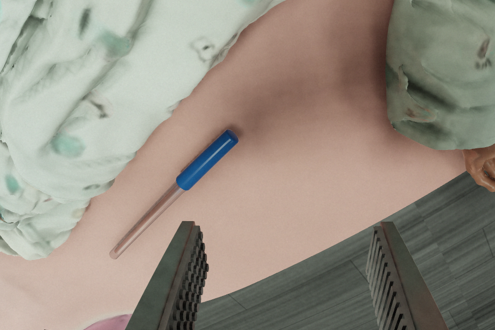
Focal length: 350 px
fingertips → the thermometer at x=150, y=215 - 10.1 centimeters.
Euclidean distance to the point at x=406, y=10 from fingertips - 10.3 centimeters.
the point at x=113, y=41 side relative to gripper (left/right) - Left.
